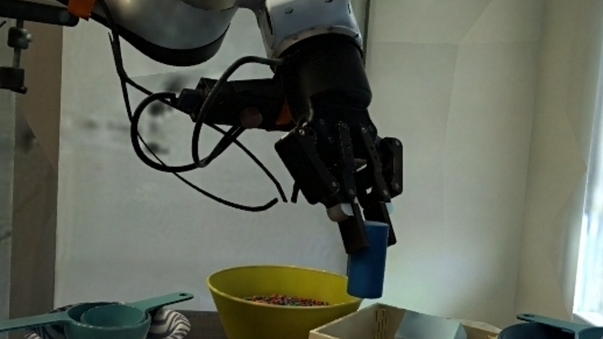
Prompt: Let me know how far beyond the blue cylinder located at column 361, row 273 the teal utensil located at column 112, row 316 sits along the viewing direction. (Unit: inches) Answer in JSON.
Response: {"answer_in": 5.1}

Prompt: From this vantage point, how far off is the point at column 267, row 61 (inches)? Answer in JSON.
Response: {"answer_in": 18.7}

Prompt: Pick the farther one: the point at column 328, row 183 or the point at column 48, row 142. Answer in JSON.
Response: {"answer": "point at column 48, row 142"}

